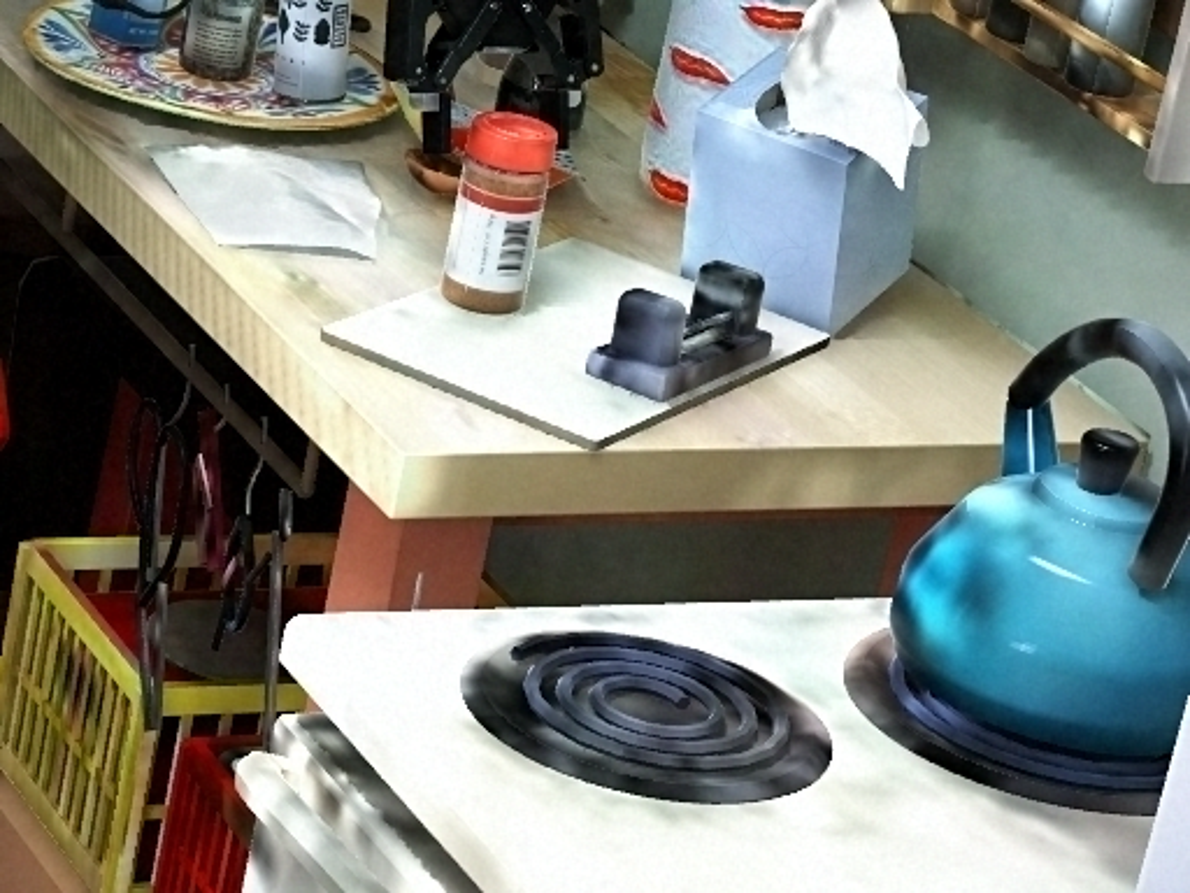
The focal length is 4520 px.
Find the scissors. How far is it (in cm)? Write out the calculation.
Position in the image: (154, 491)
Edge pixels: (159, 407), (159, 729)
Apparent size = 729 - 407 = 322 px
True size ≈ 21.3 cm
Distance = focal length * true size / apparent size = 4520 * 21.3 / 322 = 299.0 cm
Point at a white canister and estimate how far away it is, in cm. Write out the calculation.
Position in the image: (319, 59)
Edge pixels: (276, 49), (348, 53)
Apparent size = sqrt((348 - 276)^2 + (53 - 49)^2) = 72 px
True size ≈ 4.9 cm
Distance = focal length * true size / apparent size = 4520 * 4.9 / 72 = 307.6 cm
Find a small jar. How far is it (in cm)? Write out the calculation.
Position in the image: (224, 61)
Edge pixels: (181, 40), (257, 40)
Apparent size = 257 - 181 = 76 px
True size ≈ 5.3 cm
Distance = focal length * true size / apparent size = 4520 * 5.3 / 76 = 315.2 cm
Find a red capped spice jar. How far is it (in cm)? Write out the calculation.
Position in the image: (472, 254)
Edge pixels: (477, 313), (506, 169)
Apparent size = sqrt((506 - 477)^2 + (313 - 169)^2) = 147 px
True size ≈ 9.4 cm
Distance = focal length * true size / apparent size = 4520 * 9.4 / 147 = 289.0 cm
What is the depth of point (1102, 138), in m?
2.90
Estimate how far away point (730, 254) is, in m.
2.91
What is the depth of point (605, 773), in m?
2.22
